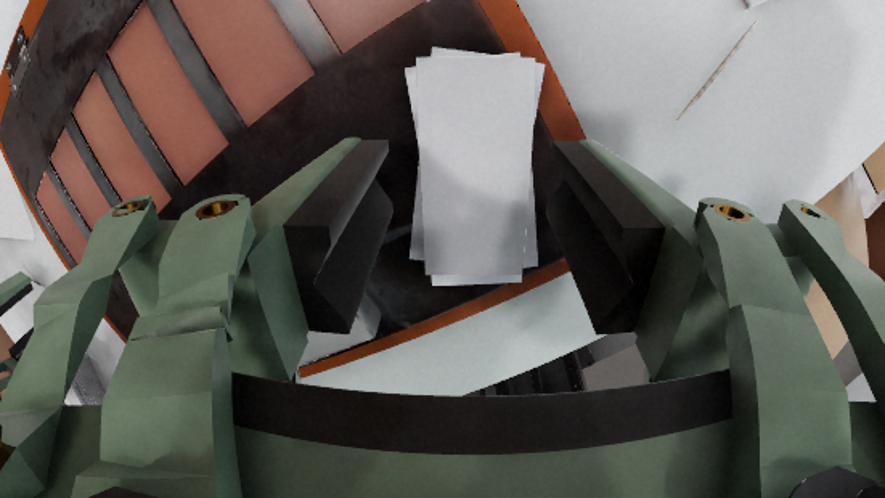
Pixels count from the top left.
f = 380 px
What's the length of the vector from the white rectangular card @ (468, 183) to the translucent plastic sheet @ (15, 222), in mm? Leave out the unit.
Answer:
375
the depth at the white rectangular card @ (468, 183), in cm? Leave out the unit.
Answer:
12.1
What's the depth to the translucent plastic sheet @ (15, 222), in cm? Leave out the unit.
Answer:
17.2
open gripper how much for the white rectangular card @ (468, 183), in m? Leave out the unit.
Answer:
0.035
